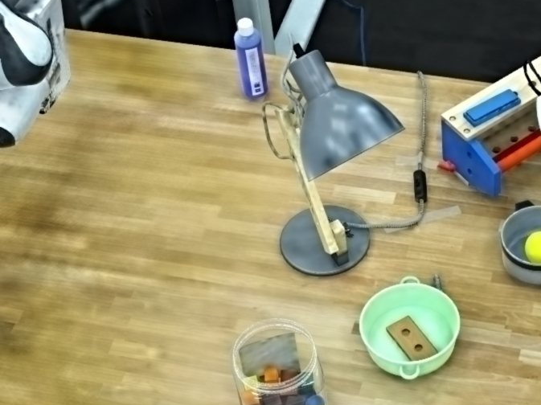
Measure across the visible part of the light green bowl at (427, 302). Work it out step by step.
Real size ≈ 15.7 cm
Opposite edges: (369, 352), (454, 304)
Size in the image = √((454 − 369)² + (352 − 304)²) = 98 px
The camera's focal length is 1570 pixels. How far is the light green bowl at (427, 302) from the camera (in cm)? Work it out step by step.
Distance from the camera = focal length × real size / size in the image = 1570 × 15.7 / 98 = 251.5 cm
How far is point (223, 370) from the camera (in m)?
2.433
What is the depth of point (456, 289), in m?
2.517
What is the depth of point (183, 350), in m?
2.461
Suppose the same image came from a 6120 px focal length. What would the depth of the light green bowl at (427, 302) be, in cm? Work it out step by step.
Distance from the camera = focal length × real size / size in the image = 6120 × 15.7 / 98 = 980.4 cm
